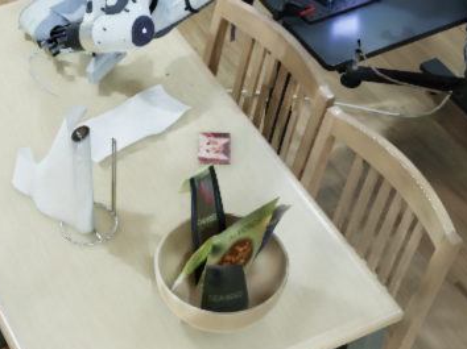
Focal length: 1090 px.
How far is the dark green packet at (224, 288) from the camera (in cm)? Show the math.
Physical span ≈ 8.3 cm
Edge pixels: (203, 288), (246, 288)
Apparent span = 246 − 203 = 43 px
Depth = focal length × physical span ÷ apparent span = 1090 × 8.3 ÷ 43 = 210.4 cm
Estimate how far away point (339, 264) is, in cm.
230.9
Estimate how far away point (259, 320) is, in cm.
212.4
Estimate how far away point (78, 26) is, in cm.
257.7
